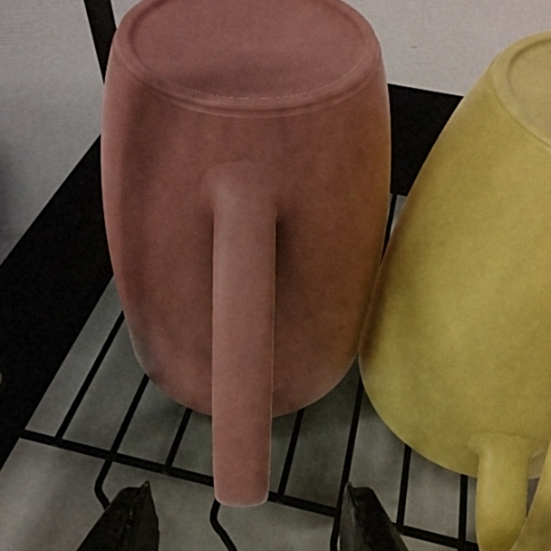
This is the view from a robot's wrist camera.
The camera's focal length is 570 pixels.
(1) For alignment with point 338,315, would you move the gripper left or right?
1: right
2: left
Solution: 1
(2) how far is the pink mug at 275,99 off the gripper centerline, left or right in millimetres?
Solution: right 4 millimetres
(3) distance gripper fingertips→point 365,120?
1: 329 millimetres
2: 164 millimetres
3: 82 millimetres
Solution: 3
(4) How far apart are the jaw tips and point 240,347?
1: 59 millimetres
2: 32 millimetres
Solution: 2
